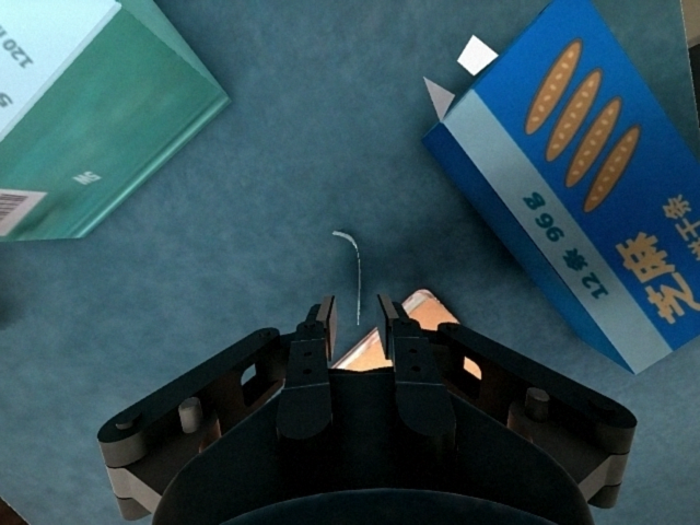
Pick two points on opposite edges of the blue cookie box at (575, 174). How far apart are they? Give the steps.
Physical size ≈ 22.3 cm
Edges: (491, 49), (687, 341)
Size in pixels = √((687 − 491)² + (341 − 49)²) = 352 px
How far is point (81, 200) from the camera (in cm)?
16.7
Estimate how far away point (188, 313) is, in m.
0.210
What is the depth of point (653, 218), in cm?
14.6
